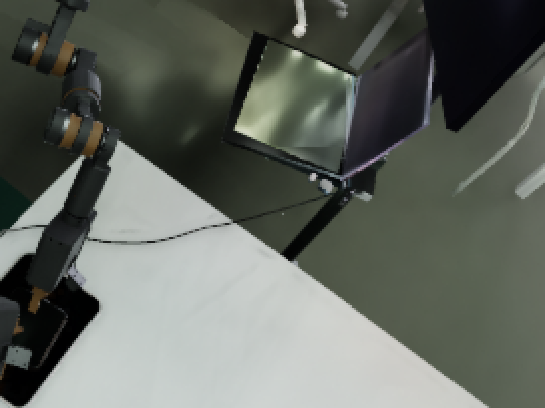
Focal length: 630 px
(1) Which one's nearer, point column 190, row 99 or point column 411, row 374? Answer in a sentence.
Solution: Point column 411, row 374 is closer to the camera.
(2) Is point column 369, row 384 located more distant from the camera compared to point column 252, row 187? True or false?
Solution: false
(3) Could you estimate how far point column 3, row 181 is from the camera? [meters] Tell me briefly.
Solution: About 1.59 m from the camera.
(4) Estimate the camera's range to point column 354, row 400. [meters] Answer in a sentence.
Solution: I'd say 1.11 m.
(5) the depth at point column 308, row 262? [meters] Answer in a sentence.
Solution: The camera is 2.18 m from point column 308, row 262.
